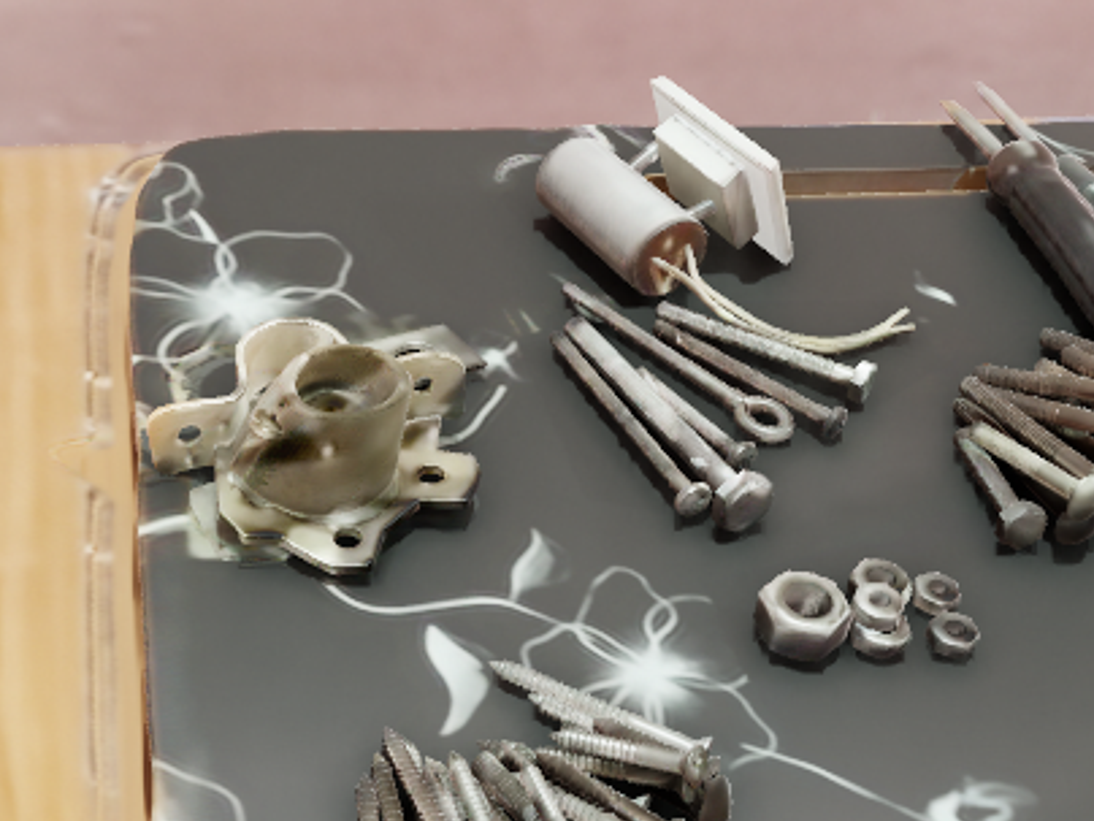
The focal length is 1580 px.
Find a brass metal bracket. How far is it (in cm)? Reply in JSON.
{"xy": [356, 402], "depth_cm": 37.7}
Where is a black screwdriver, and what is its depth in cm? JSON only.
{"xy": [1087, 269], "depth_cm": 48.3}
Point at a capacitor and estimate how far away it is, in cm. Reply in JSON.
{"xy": [635, 220], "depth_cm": 46.2}
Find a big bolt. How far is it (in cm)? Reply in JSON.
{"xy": [729, 502], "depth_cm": 38.4}
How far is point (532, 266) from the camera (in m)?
0.48
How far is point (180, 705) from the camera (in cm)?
32.2
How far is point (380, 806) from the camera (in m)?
0.31
